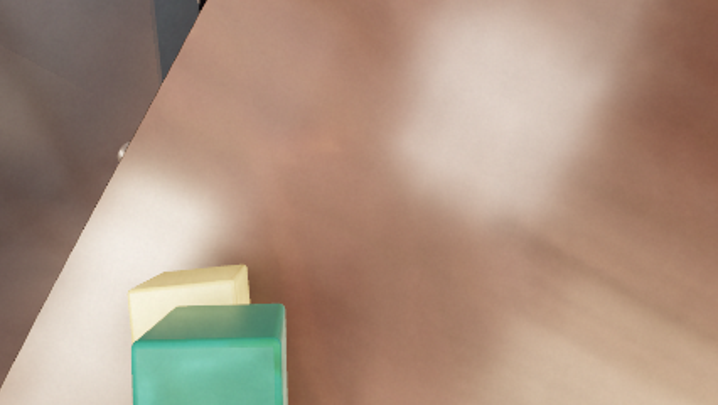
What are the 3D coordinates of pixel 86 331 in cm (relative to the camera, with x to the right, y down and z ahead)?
(-9.1, 4.2, 12.3)

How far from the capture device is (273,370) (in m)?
0.077

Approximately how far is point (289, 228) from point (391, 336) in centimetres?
4.9

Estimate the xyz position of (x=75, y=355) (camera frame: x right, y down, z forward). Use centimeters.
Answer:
(-9.5, 5.0, 12.2)

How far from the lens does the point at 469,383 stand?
0.470 ft

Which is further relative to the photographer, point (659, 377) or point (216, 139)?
point (659, 377)

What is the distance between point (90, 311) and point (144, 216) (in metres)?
0.036

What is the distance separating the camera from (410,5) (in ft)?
0.459

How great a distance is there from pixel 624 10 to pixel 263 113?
0.123 meters

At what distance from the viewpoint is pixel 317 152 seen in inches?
5.32

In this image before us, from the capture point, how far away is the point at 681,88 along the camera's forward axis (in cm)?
15.5

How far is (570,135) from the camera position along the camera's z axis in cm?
14.9

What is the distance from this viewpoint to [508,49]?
0.145 m

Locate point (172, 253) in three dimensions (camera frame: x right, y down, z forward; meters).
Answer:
(-0.063, 0.017, 0.127)

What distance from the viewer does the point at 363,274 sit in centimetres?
13.8

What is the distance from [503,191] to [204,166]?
3.88 inches

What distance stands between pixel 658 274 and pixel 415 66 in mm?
106

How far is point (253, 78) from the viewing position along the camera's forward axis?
5.18 inches

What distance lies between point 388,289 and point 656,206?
9.3 cm
